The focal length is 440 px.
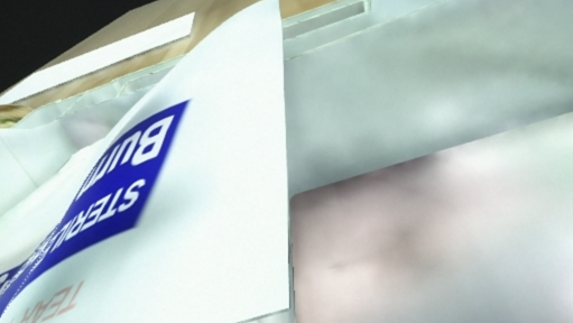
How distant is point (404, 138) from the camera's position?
0.123 m

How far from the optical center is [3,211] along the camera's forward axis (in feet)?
0.483

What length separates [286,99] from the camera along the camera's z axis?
0.116 meters

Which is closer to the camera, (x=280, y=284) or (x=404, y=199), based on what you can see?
(x=280, y=284)

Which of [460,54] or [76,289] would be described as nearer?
[76,289]

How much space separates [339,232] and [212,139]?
51 mm

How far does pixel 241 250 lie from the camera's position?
38 millimetres

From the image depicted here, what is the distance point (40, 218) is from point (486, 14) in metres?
0.126

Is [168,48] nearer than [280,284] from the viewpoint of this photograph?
No

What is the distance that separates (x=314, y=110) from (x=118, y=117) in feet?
0.348

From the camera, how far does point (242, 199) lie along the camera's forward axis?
0.151 feet

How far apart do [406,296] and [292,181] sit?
56 millimetres

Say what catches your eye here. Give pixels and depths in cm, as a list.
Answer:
- white paper sheet (75, 66): 64.8 cm

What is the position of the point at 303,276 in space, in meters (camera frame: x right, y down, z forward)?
(0.004, 0.025, 0.095)

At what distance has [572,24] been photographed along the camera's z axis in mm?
109

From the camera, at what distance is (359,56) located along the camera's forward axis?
0.112m

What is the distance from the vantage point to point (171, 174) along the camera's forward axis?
0.190 feet

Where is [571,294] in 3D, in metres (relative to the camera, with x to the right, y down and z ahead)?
(0.048, 0.022, 0.069)
